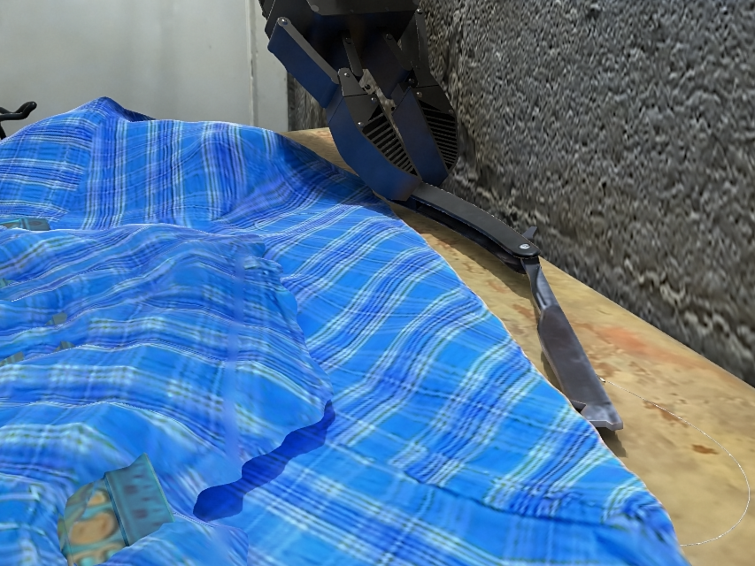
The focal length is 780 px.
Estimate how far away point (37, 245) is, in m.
0.350
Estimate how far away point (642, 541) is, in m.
0.189
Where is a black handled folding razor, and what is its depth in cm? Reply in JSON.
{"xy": [424, 196], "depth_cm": 44.5}
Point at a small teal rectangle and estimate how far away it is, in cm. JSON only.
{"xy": [121, 495], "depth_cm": 20.8}
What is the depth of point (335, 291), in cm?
36.1
